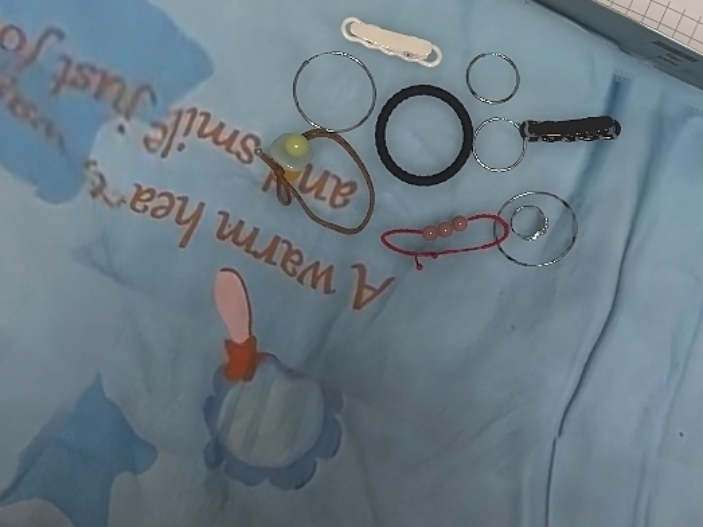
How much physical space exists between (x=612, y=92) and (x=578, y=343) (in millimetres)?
148

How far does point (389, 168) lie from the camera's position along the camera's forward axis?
1.395ft

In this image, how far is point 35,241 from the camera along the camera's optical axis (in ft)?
1.260

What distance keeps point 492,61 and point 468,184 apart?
0.071 metres

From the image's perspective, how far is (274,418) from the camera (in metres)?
0.381

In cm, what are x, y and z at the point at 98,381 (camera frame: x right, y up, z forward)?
(-12.1, -5.6, 37.6)

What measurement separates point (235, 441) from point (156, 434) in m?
0.038

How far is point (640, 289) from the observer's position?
421 millimetres

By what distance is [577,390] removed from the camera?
0.410 metres

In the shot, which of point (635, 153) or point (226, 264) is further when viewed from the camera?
point (635, 153)

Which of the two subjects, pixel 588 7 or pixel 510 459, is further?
pixel 588 7

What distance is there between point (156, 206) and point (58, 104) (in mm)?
71

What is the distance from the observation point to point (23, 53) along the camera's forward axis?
397 millimetres

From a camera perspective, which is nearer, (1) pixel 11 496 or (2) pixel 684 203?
(1) pixel 11 496

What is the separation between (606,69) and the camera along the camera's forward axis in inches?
17.43

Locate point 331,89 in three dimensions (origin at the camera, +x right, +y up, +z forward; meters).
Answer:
(-0.011, 0.095, 0.427)

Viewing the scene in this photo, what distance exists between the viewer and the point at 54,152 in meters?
0.393
